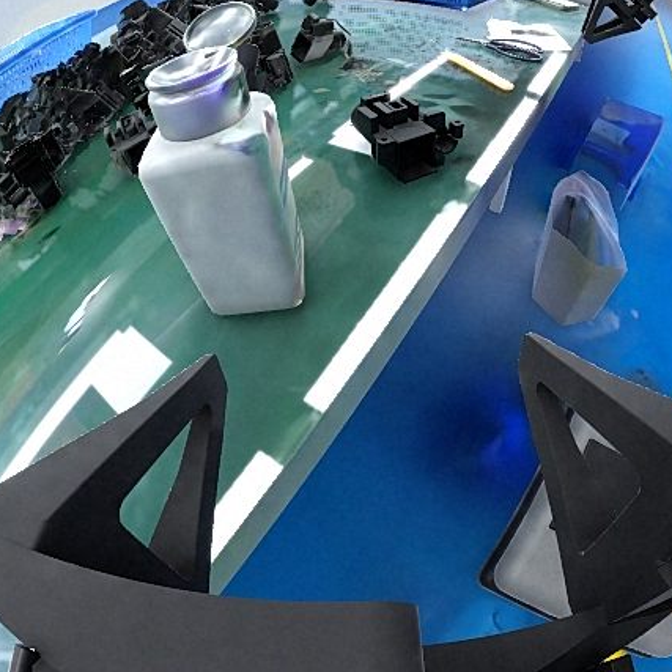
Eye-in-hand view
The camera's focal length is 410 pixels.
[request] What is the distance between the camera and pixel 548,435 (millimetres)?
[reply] Approx. 95 mm
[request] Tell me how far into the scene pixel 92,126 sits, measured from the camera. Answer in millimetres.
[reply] Approx. 365 mm
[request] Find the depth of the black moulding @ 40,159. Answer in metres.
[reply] Approx. 0.273 m
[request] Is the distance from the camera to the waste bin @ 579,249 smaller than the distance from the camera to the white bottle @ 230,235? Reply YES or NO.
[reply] NO
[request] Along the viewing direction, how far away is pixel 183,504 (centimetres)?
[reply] Approx. 9.7 cm
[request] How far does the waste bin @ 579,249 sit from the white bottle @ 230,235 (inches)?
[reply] Approx. 32.9 in
